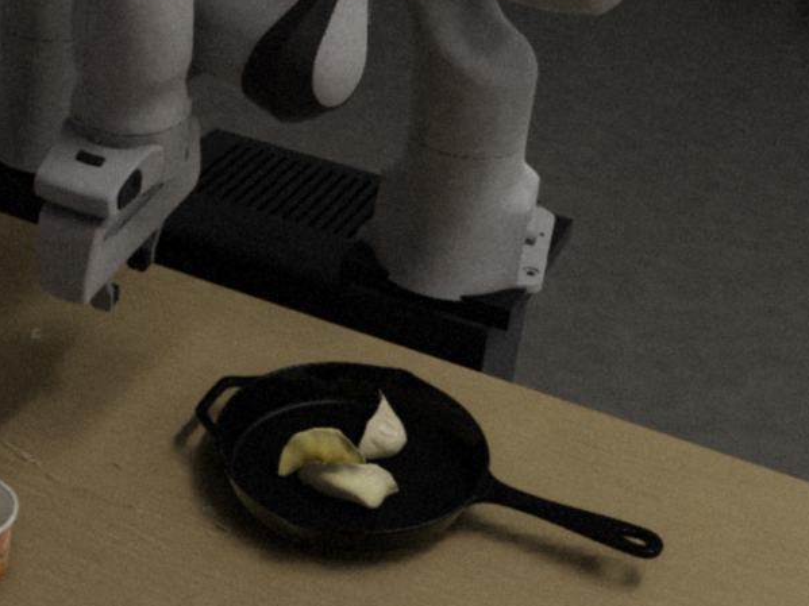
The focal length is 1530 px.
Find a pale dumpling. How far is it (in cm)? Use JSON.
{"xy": [355, 477], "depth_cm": 115.1}
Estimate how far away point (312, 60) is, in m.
1.06
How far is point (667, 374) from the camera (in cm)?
269.2
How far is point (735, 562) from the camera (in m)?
1.15
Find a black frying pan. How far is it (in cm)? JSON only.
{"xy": [258, 431], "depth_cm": 123.6}
